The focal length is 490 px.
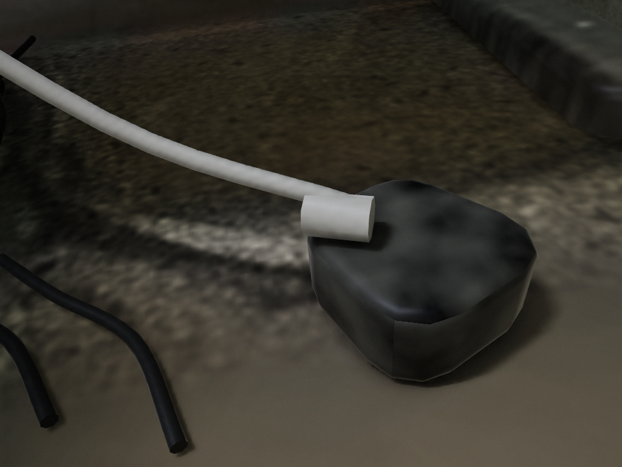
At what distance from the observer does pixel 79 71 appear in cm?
42.4

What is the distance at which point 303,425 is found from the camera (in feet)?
0.52

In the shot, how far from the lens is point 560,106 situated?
28.4cm

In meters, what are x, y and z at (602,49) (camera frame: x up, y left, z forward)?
(0.108, -0.171, 0.286)

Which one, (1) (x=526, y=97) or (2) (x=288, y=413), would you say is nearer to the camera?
(2) (x=288, y=413)

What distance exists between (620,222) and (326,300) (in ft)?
0.47

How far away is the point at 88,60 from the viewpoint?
0.44 metres

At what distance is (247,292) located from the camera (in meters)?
0.21

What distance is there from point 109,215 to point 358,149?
0.470 ft

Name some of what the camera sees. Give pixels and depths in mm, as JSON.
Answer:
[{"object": "dark grey block", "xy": [392, 294], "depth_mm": 152}]

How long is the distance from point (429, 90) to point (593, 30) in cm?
10.6

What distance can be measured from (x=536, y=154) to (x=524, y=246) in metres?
0.13

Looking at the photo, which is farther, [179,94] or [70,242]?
[179,94]

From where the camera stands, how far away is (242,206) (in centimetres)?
25.4

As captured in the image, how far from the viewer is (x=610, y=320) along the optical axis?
181 mm

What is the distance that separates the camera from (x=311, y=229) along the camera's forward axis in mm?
167

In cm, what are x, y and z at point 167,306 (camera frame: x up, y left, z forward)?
(-3.0, 6.0, 20.4)

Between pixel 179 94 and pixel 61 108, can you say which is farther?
pixel 179 94
